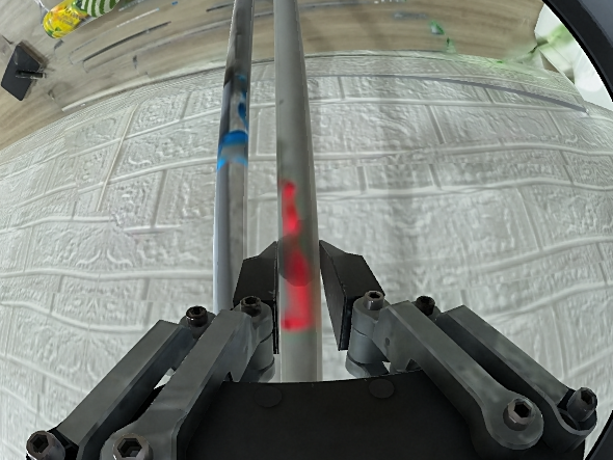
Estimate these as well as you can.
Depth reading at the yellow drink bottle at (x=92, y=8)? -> about 25 centimetres
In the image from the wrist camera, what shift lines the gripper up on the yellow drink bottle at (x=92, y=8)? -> 26 centimetres to the left; 25 centimetres up
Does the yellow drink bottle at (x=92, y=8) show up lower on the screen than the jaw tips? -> no
